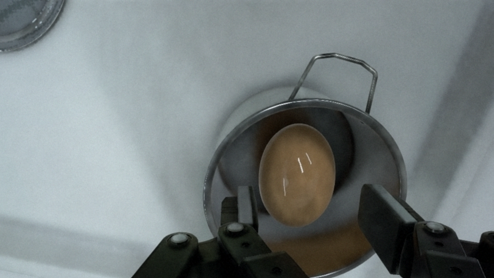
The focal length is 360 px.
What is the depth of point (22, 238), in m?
0.252
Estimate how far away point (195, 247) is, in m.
0.109
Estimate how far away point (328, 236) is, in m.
0.213
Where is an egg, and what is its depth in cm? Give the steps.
Location: (282, 170)
Opposite edges: (297, 123), (297, 227)
Span in pixels = 227 - 123 = 104 px
Actual span ≈ 6.0 cm
Distance from the camera = focal length * actual span / span in pixels = 360 * 6.0 / 104 = 20.8 cm
